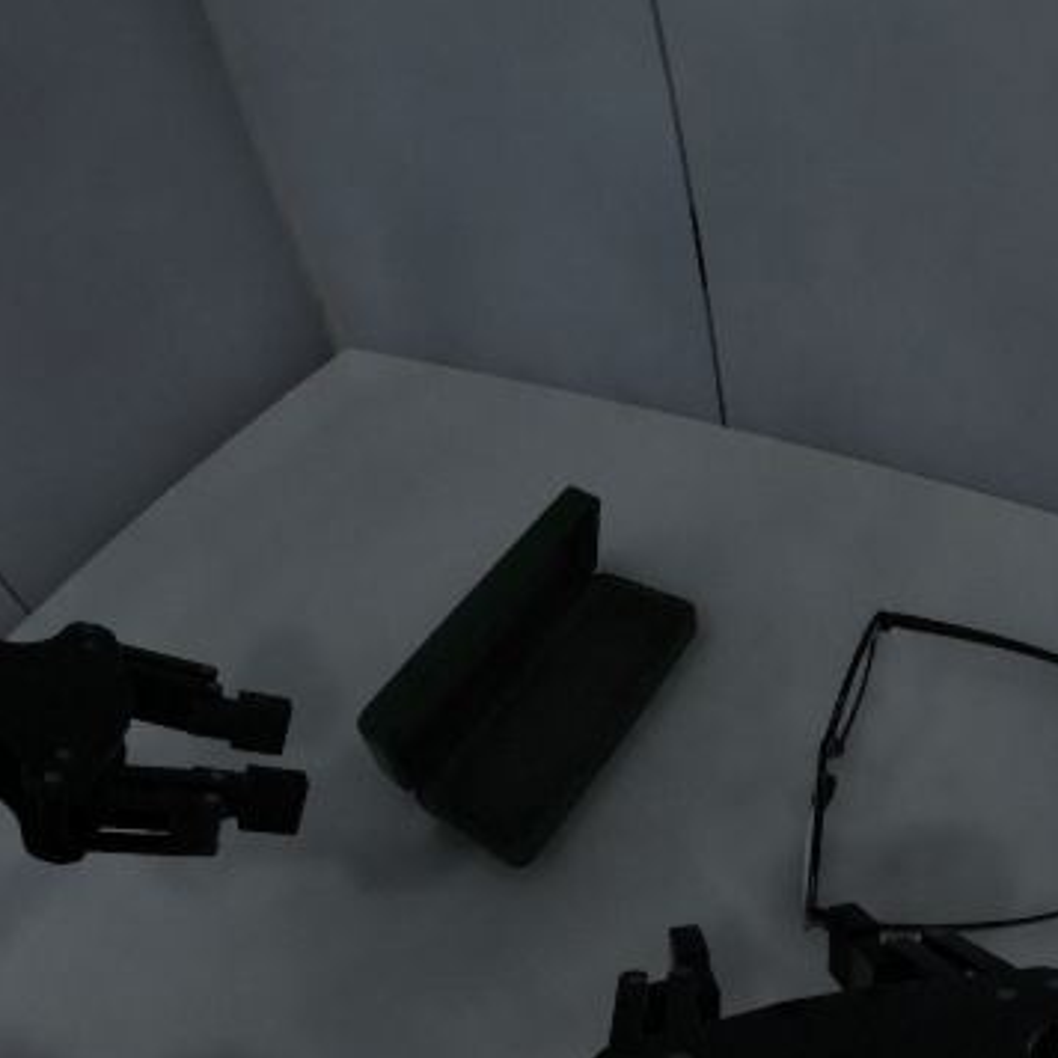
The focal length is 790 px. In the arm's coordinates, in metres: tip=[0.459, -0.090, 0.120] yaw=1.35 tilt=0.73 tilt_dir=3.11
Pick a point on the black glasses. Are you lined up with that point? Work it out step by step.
Black glasses: pixel (821, 780)
Going straight down, the gripper lands at: (765, 1033)
Offset right in the image ≈ 0.035 m
Offset up in the image ≈ 0.082 m
Image right, in the arm's axes = (cos(yaw), sin(yaw)) = (cos(1.35), sin(1.35)) = (0.219, 0.976)
Image up, in the arm's axes = (-sin(yaw), cos(yaw)) = (-0.976, 0.219)
Move = offset right * image right + offset up * image up = 0.035 * (0.219, 0.976) + 0.082 * (-0.976, 0.219) = (-0.072, 0.052) m
New position = tip + move = (0.459, -0.090) + (-0.072, 0.052) = (0.387, -0.038) m
Distance to move = sqrt((-0.072)^2 + 0.052^2) = 0.089 m
Lined up (within 0.02 m)? 0.089 >= 0.02, so no
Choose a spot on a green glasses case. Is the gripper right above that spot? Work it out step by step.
Green glasses case: pixel (536, 726)
Going straight down, the gripper lands at: (765, 1033)
Offset right in the image ≈ -0.085 m
Offset up in the image ≈ 0.163 m
Image right, in the arm's axes = (cos(yaw), sin(yaw)) = (cos(1.35), sin(1.35)) = (0.219, 0.976)
Image up, in the arm's axes = (-sin(yaw), cos(yaw)) = (-0.976, 0.219)
Move = offset right * image right + offset up * image up = -0.085 * (0.219, 0.976) + 0.163 * (-0.976, 0.219) = (-0.178, -0.047) m
New position = tip + move = (0.459, -0.090) + (-0.178, -0.047) = (0.281, -0.137) m
Distance to move = sqrt((-0.178)^2 + (-0.047)^2) = 0.184 m
Lined up (within 0.02 m)? 0.184 >= 0.02, so no
